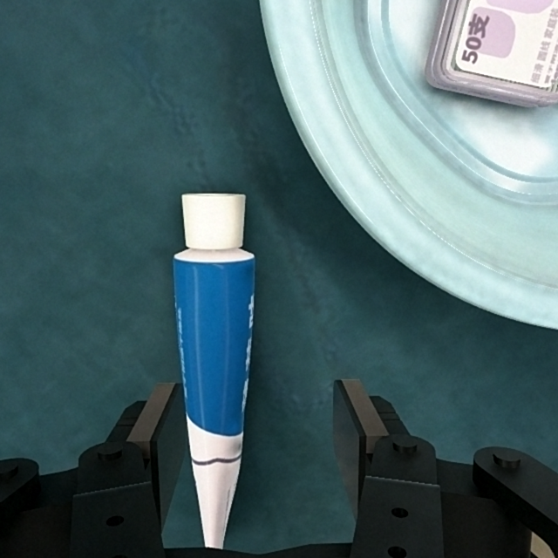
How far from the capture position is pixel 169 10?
0.246 metres

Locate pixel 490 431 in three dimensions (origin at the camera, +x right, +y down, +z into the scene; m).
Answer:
(0.116, 0.083, 0.299)

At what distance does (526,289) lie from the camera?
191 mm

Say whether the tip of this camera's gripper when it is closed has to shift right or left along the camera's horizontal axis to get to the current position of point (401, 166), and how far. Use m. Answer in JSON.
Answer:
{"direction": "right", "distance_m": 0.052}

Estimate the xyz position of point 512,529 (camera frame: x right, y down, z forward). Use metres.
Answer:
(0.043, 0.047, 0.101)

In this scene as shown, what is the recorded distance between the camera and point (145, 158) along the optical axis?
0.262 meters

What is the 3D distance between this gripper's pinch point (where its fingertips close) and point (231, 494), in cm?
13.5

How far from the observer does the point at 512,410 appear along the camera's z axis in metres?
0.296

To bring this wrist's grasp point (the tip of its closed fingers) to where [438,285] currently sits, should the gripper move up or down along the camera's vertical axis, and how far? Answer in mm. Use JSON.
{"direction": "up", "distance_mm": 37}

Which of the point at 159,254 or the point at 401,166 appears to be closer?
the point at 401,166

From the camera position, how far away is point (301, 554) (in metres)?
0.082

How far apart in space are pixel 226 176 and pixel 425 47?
10.8 cm

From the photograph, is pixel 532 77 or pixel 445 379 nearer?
pixel 532 77

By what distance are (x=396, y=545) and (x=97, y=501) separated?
0.045 metres

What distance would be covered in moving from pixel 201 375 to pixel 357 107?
0.436 ft

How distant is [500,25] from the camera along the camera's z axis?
0.220 metres

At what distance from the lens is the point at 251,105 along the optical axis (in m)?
0.256

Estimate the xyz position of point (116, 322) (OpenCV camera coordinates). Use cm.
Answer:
(-8.4, 2.2, 28.2)

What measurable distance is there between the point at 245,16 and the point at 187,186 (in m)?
0.082

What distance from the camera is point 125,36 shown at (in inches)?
9.77

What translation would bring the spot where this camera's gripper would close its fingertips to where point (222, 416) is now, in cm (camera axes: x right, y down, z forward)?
(-2.0, 2.4, 9.9)

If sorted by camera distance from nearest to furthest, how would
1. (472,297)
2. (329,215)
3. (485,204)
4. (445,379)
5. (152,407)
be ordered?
(152,407), (472,297), (485,204), (329,215), (445,379)

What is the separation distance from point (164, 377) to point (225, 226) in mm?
98

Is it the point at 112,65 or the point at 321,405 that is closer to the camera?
the point at 112,65

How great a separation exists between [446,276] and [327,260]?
9.2 cm

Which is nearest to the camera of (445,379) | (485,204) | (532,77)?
(532,77)

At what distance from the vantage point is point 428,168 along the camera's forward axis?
236 mm
